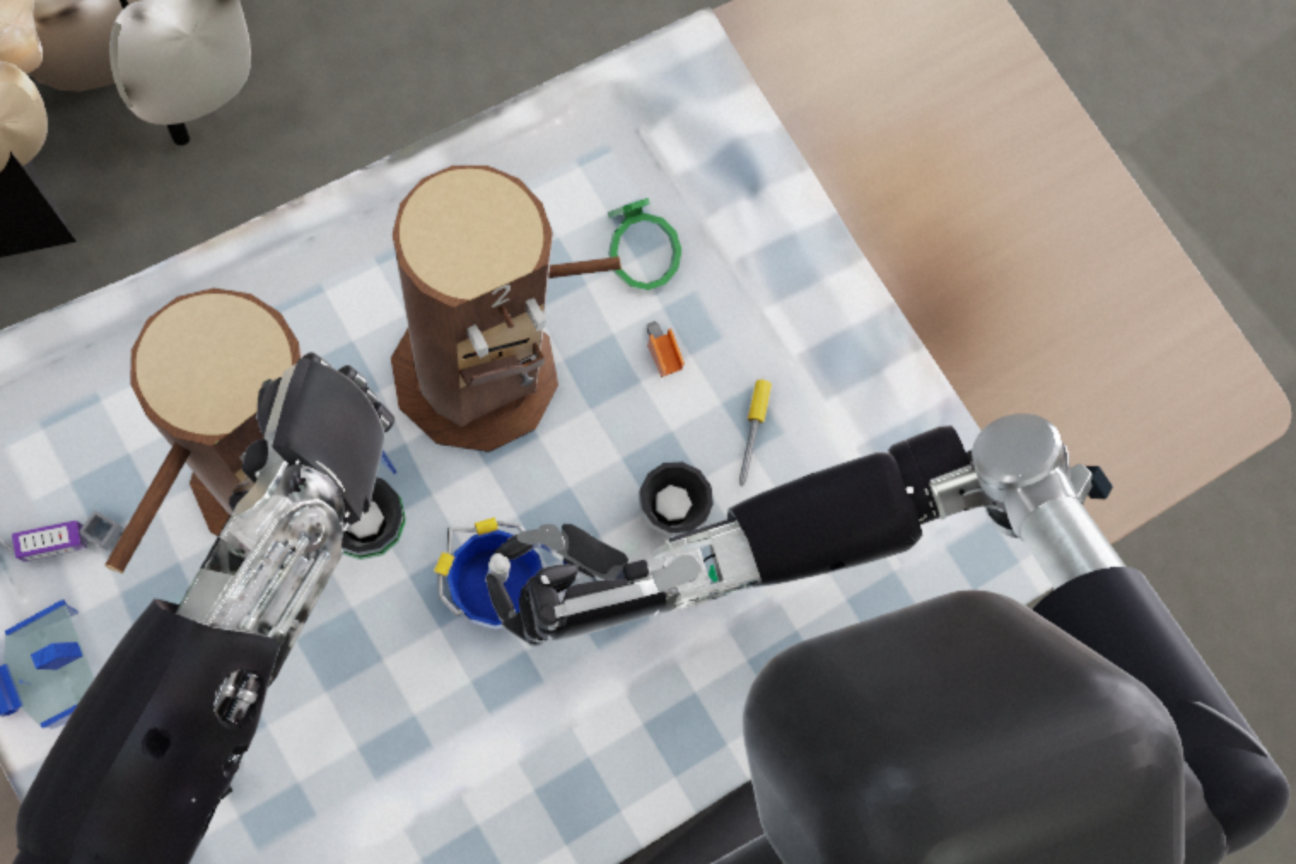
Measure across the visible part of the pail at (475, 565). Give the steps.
Actual size ≈ 8.1 cm
Edges: (464, 612), (487, 519)
Size in pixels = √((487 − 464)² + (612 − 519)²) = 96 px
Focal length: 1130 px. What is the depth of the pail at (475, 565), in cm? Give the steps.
Depth = focal length × actual size ÷ size in pixels = 1130 × 8.1 ÷ 96 = 95.3 cm
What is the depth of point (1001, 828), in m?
0.403
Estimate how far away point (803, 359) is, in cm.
107.1
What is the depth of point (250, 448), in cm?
60.8
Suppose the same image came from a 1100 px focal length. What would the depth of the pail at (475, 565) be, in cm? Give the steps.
Depth = focal length × actual size ÷ size in pixels = 1100 × 8.1 ÷ 96 = 92.8 cm
